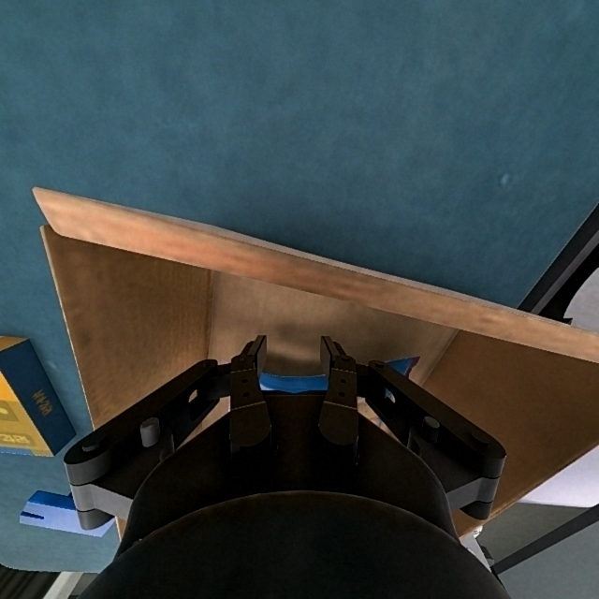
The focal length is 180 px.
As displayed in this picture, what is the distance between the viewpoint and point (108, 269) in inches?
2.79

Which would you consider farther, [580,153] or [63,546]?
[63,546]

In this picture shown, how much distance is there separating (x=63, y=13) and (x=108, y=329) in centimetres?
18.0

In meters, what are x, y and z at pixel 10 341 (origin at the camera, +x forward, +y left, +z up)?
(0.172, 0.276, -0.040)

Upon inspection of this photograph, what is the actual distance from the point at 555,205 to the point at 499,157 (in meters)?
0.068

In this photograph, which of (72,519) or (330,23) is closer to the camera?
(330,23)

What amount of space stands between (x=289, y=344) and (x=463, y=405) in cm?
17.2

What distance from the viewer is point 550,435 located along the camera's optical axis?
4.57 inches

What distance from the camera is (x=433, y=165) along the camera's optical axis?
132 mm

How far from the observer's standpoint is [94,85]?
0.365 ft

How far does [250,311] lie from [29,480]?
46.3 centimetres

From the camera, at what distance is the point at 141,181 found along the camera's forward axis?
0.131 m

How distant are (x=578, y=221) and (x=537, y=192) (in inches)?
2.01

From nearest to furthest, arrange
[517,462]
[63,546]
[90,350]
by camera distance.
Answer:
[90,350] → [517,462] → [63,546]

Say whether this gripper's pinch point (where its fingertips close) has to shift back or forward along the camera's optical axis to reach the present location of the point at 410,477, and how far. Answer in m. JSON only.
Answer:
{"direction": "back", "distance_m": 0.101}

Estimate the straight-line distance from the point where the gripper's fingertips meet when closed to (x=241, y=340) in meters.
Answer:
0.063

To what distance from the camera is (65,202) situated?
4.8cm

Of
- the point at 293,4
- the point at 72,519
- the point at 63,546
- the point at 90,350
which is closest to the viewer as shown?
the point at 90,350

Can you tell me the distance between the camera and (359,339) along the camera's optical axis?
186 mm

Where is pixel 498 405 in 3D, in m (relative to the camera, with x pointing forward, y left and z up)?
(0.144, -0.159, -0.085)

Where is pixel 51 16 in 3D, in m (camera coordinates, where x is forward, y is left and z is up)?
(0.100, 0.138, 0.158)

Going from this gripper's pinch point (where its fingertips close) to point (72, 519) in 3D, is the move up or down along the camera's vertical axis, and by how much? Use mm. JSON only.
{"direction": "down", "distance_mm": 217}

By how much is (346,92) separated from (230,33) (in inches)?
2.93

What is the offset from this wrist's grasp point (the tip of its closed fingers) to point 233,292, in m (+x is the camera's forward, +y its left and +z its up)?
(0.012, 0.055, 0.047)

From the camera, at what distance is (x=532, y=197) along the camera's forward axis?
14.2 centimetres

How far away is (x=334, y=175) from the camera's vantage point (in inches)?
5.22

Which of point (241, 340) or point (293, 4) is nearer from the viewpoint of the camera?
point (293, 4)
